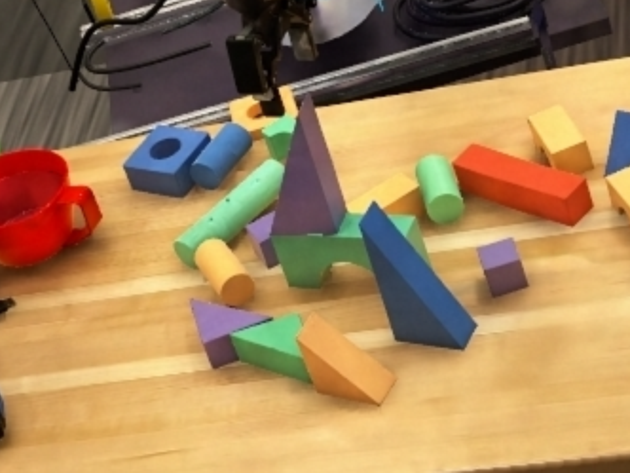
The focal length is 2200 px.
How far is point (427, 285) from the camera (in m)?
2.116
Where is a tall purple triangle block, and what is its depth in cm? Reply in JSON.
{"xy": [319, 196], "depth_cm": 218.5}
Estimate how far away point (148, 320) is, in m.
2.309
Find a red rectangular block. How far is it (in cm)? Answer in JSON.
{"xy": [528, 196], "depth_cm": 224.0}
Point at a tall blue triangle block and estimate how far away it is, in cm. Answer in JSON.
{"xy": [418, 318], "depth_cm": 212.4}
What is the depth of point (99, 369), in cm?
226.8
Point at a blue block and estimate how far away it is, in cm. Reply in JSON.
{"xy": [171, 147], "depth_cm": 251.6}
